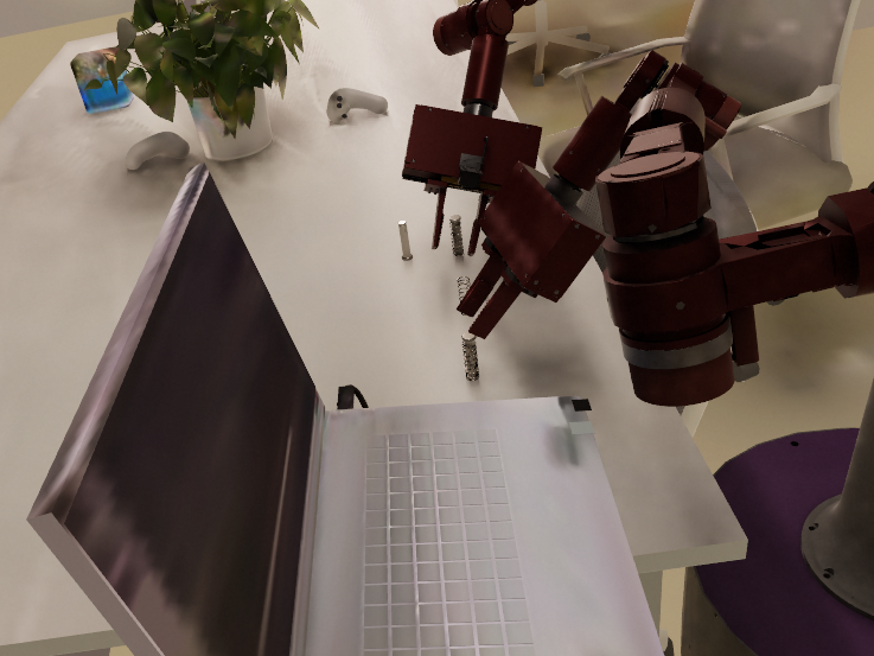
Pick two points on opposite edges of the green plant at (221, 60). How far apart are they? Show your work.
Actual size ≈ 32.6 cm
Endpoints: (130, 17), (284, 89)
Size in pixels = √((284 - 130)² + (89 - 17)²) = 170 px
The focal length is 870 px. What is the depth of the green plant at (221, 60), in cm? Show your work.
Depth = focal length × actual size / size in pixels = 870 × 32.6 / 170 = 166.8 cm
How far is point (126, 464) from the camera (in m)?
0.417
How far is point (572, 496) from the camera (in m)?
0.661
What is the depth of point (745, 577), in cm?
124.8
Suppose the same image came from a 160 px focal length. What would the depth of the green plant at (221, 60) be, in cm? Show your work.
Depth = focal length × actual size / size in pixels = 160 × 32.6 / 170 = 30.7 cm
